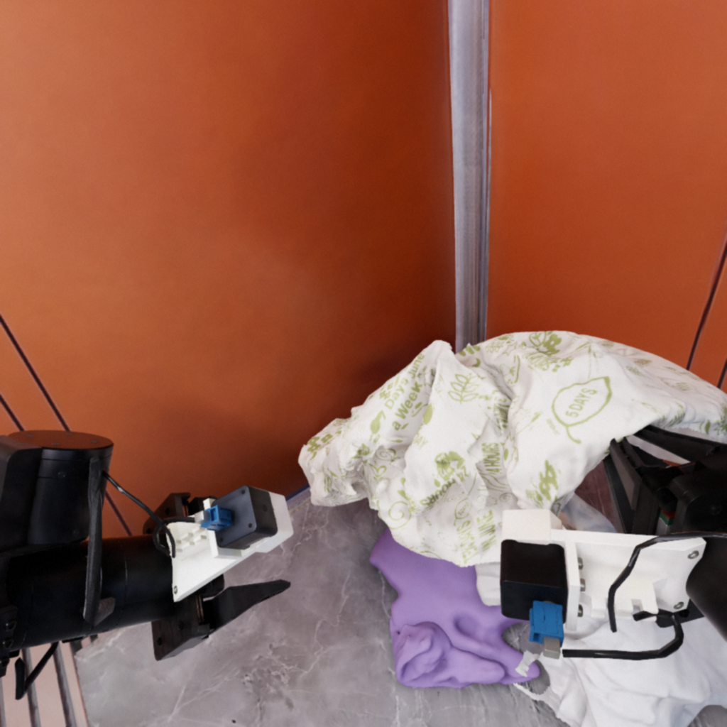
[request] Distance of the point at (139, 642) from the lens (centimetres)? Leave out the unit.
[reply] 56.5
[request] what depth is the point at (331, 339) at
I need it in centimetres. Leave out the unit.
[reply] 70.4
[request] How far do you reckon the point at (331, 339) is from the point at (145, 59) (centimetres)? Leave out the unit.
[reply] 38.9
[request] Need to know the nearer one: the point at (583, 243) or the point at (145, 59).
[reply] point at (145, 59)
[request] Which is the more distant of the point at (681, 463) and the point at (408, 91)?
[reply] point at (408, 91)
